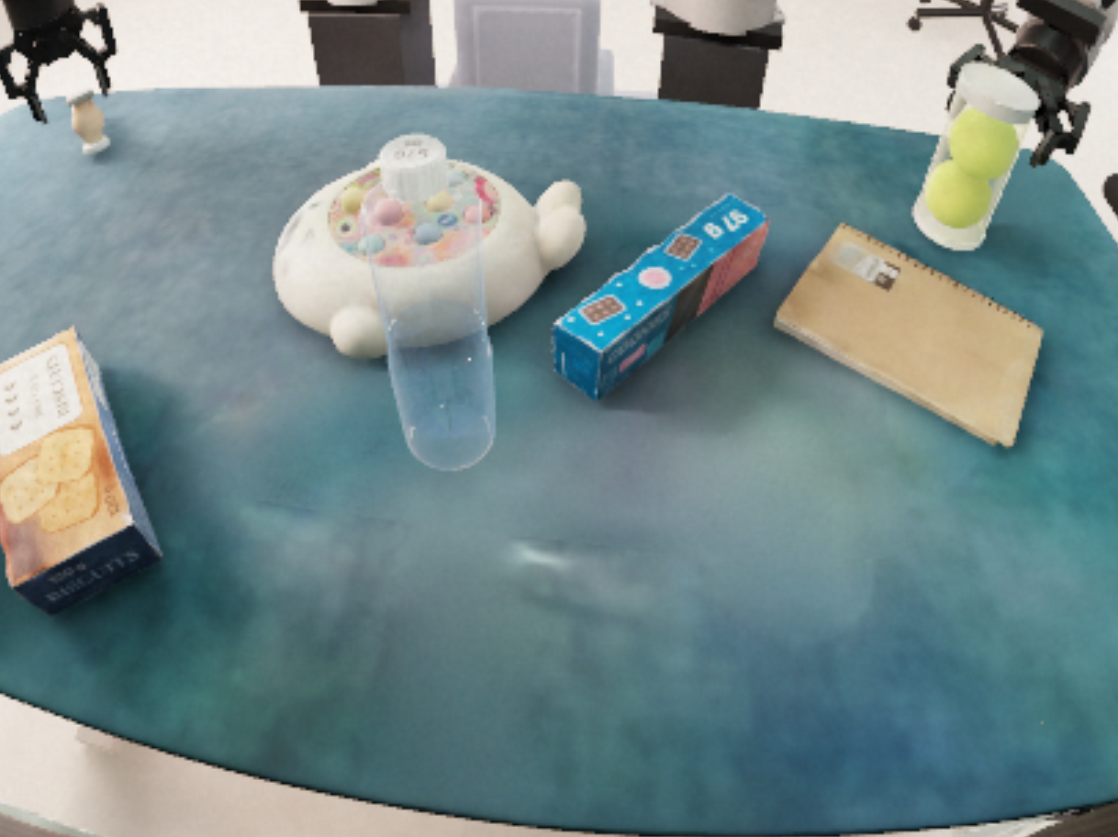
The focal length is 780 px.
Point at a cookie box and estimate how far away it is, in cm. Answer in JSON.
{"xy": [676, 282], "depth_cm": 55.9}
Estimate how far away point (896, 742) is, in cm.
38.0
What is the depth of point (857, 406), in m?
0.549
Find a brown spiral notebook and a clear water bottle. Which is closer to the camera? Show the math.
Brown spiral notebook: at (860, 298), depth: about 61.2 cm
Clear water bottle: at (425, 364), depth: about 43.0 cm
Depths: 43.0 < 61.2
Closer to the camera: clear water bottle
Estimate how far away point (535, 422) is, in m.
0.543
